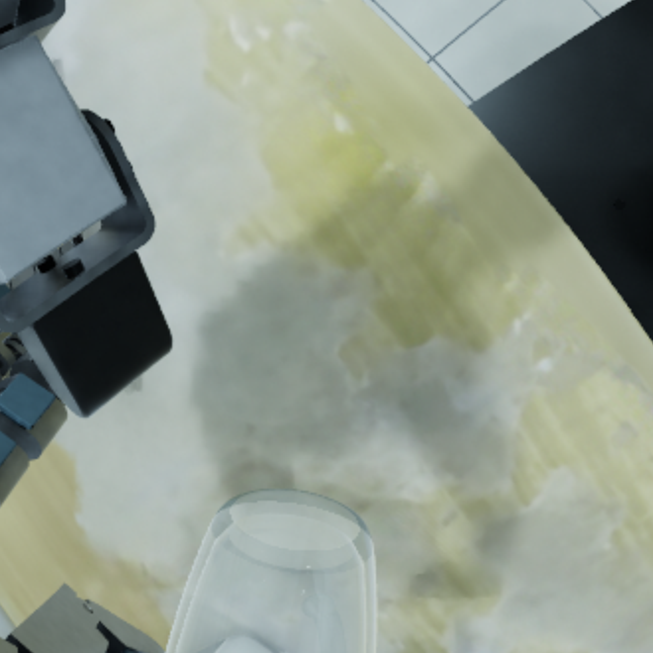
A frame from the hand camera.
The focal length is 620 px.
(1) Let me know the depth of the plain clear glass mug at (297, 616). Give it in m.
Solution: 0.159 m
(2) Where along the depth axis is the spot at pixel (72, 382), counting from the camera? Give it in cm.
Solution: 10.4 cm
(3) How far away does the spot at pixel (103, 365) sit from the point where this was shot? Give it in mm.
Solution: 108 mm
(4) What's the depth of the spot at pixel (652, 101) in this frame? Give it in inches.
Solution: 24.1 in
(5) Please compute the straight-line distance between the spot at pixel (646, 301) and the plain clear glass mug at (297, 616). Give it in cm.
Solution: 61.8 cm
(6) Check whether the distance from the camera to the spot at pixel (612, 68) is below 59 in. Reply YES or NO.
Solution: YES
